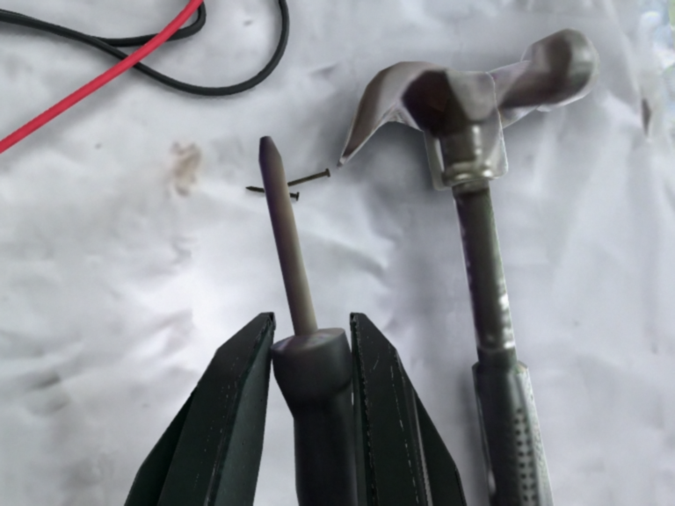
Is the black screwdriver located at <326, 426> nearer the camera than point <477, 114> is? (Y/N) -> Y
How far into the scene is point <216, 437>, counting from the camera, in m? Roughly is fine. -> approx. 0.06 metres
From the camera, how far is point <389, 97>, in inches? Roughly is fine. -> approx. 5 inches
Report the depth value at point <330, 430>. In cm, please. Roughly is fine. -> approx. 8 centimetres
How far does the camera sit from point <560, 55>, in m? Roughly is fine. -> approx. 0.15 metres
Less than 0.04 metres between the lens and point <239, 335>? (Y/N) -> N
